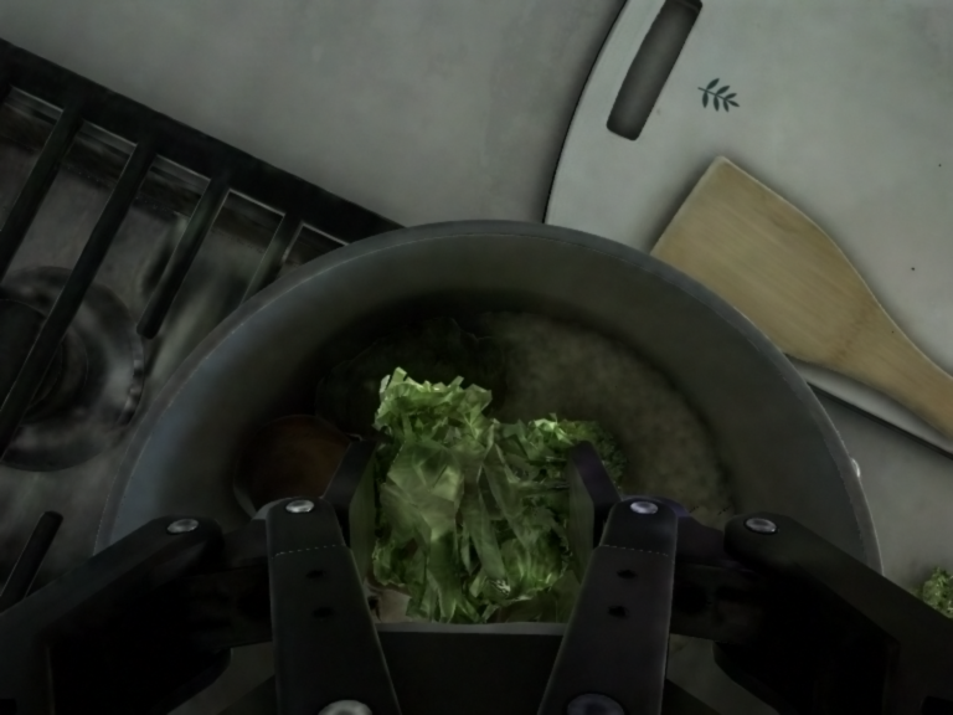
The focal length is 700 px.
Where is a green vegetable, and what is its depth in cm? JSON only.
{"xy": [444, 423], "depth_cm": 16.8}
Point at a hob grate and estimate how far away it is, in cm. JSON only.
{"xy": [91, 109], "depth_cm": 29.7}
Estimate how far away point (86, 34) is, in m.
0.35
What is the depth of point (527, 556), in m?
0.15
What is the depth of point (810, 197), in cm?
33.3
